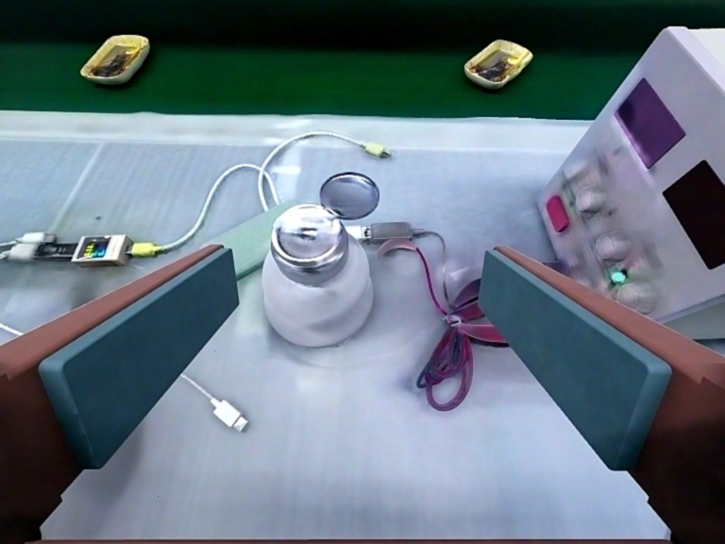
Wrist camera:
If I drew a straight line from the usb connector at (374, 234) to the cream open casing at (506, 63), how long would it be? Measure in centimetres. approximately 31.9cm
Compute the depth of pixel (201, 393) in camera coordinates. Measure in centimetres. approximately 23.0cm
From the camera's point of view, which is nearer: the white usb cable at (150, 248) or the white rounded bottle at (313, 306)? the white rounded bottle
